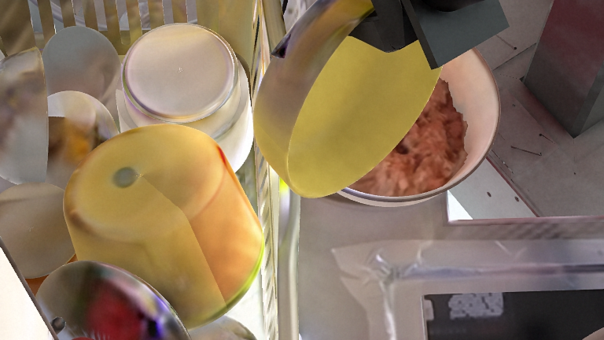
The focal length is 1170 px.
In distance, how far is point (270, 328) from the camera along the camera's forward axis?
92.4 centimetres

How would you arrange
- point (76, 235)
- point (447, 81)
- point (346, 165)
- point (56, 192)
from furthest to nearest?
point (447, 81) → point (56, 192) → point (76, 235) → point (346, 165)

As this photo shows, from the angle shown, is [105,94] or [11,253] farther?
[105,94]

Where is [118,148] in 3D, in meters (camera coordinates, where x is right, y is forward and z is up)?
(-0.144, 0.919, 0.017)

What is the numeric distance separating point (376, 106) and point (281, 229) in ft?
0.411

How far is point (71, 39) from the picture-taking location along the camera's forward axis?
0.994 meters

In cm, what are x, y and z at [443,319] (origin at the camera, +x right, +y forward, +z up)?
(12.3, 101.3, -13.0)

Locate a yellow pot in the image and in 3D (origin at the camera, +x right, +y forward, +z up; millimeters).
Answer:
[138,226], at (-118, 844, -41)

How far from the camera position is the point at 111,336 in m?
0.864

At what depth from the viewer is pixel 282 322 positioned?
82.7 centimetres

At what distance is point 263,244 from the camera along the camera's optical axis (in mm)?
934

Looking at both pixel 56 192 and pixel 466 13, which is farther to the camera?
pixel 56 192

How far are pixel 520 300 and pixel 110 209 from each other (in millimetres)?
377

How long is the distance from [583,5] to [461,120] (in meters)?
0.483

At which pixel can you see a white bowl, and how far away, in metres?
[481, 109], 1.061 metres

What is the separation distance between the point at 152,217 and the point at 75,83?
0.639 feet

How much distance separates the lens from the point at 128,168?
35.33 inches

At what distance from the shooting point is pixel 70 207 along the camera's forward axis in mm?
879

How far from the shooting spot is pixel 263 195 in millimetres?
980
